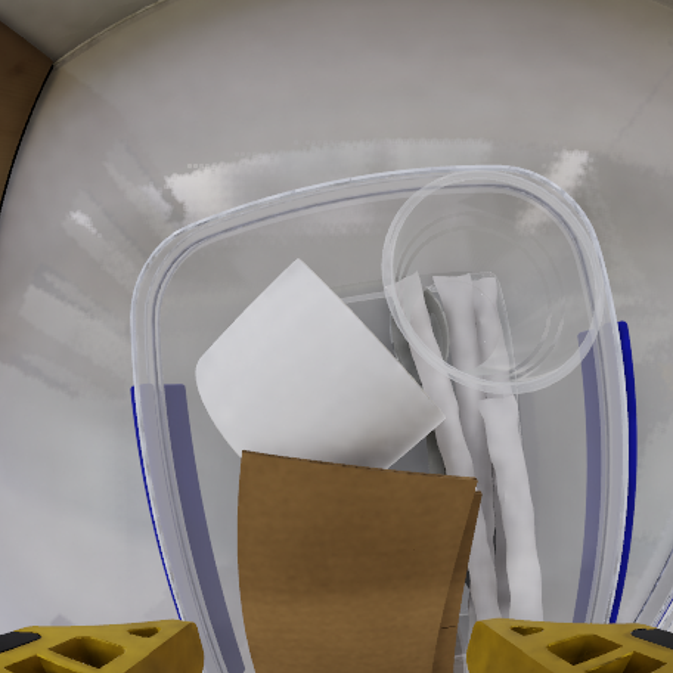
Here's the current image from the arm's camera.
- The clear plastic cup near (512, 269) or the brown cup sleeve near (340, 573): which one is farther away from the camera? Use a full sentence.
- Of the clear plastic cup near (512, 269) and the brown cup sleeve near (340, 573), the more remote from the camera is the clear plastic cup.
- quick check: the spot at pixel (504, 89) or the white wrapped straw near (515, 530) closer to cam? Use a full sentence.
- For the spot at pixel (504, 89) versus the white wrapped straw near (515, 530), closer to the camera is the white wrapped straw near (515, 530).
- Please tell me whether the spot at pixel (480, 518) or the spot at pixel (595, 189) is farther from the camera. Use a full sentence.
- Depth comparison of the spot at pixel (480, 518) and the spot at pixel (595, 189): the farther is the spot at pixel (595, 189).
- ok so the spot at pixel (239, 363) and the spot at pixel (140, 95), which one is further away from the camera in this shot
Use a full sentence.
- Looking at the spot at pixel (239, 363) and the spot at pixel (140, 95), the one further back is the spot at pixel (140, 95).
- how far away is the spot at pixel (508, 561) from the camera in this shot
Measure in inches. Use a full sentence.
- The spot at pixel (508, 561) is at a depth of 3.5 inches.
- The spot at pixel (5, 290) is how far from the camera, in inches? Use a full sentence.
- The camera is separated from the spot at pixel (5, 290) by 8.0 inches.
